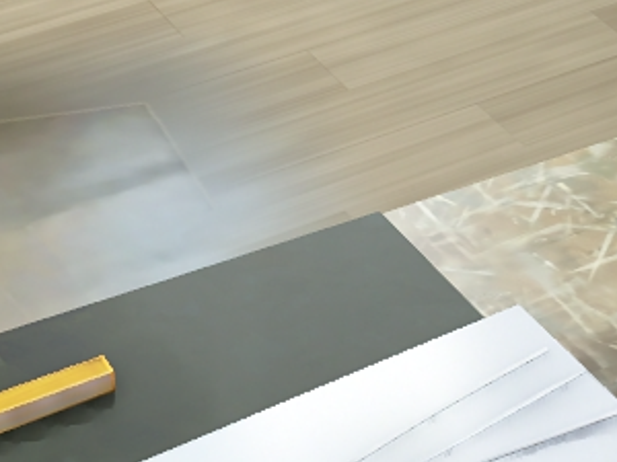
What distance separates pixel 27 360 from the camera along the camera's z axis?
1.734 metres

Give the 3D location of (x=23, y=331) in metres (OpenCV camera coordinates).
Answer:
(-0.275, 0.097, 1.766)

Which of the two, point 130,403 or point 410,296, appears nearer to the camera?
point 130,403

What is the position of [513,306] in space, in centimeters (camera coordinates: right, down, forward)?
(20.0, 7.4, 179.7)

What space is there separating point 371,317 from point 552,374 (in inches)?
7.33

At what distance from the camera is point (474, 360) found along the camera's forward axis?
1.737 metres

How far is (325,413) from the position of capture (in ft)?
5.509

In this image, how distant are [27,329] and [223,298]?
0.193 meters

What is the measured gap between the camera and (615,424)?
1.673 m

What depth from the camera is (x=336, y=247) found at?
1.870 metres

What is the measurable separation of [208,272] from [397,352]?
218mm

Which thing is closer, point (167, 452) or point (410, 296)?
point (167, 452)

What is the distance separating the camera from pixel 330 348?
175.2 cm

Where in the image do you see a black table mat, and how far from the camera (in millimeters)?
[313, 306], 1798 millimeters

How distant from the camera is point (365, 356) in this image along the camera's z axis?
1744mm

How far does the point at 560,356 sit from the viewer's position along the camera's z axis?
1.743m

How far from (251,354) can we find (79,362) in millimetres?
164
